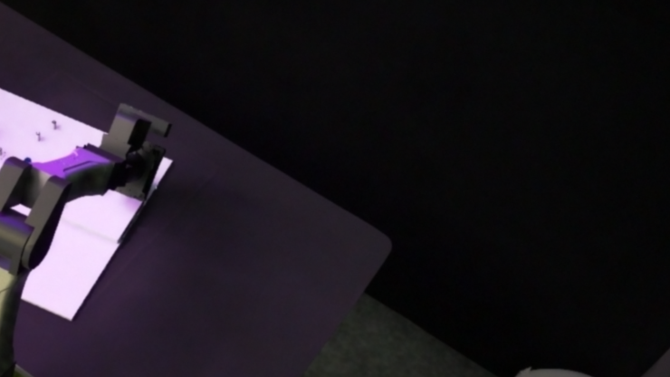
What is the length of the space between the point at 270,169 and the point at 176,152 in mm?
185

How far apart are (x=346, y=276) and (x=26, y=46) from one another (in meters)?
0.809

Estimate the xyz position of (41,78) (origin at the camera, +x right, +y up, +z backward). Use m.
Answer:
(-0.584, 0.219, -1.857)

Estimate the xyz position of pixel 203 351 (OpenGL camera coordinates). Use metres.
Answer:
(-0.222, -0.273, -1.571)

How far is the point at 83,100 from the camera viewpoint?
1.845 m

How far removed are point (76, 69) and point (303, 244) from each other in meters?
0.596

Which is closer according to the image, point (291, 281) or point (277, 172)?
point (291, 281)

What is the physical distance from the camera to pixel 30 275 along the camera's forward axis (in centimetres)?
158.4

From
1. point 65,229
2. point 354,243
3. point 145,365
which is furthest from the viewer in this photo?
point 354,243

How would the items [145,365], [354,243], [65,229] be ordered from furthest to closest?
[354,243]
[65,229]
[145,365]

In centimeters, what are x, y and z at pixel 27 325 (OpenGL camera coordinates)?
(-50.7, -22.6, -153.4)

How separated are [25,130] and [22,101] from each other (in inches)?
2.89

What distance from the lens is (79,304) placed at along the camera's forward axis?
5.148 feet

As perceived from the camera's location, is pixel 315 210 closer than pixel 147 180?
No

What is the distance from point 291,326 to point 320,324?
0.177 ft

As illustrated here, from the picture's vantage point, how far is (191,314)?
160.8 centimetres

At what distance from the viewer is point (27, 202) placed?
1.261m

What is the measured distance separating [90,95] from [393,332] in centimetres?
112.1

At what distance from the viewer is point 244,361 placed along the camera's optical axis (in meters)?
1.575

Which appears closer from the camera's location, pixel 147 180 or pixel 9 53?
pixel 147 180

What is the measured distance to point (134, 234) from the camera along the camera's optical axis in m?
1.682

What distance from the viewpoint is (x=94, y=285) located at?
160.3 centimetres

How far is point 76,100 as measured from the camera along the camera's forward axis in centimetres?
184.2
